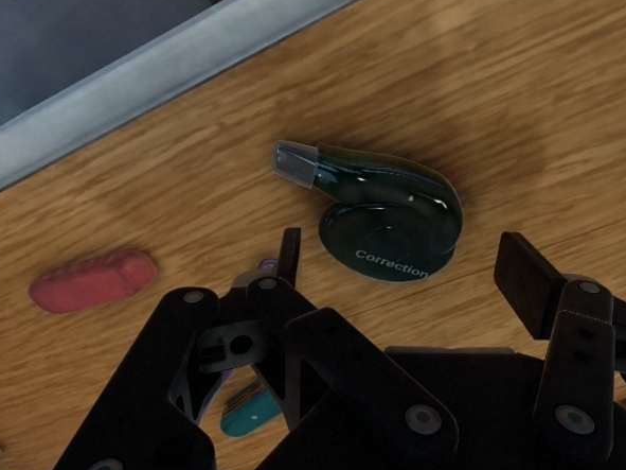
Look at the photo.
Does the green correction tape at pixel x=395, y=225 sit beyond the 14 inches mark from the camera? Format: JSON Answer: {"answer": false}
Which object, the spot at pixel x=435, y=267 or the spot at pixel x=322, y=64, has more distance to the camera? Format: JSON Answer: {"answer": "spot at pixel x=435, y=267"}
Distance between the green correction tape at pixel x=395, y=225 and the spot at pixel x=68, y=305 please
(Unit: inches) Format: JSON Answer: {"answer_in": 6.2}
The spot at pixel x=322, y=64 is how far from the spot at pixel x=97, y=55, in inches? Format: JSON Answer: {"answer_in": 14.2}
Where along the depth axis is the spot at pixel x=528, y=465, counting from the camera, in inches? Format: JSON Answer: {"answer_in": 2.8}
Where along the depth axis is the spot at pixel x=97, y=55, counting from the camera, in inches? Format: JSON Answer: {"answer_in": 16.5}
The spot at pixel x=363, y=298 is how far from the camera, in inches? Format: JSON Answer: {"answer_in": 8.7}
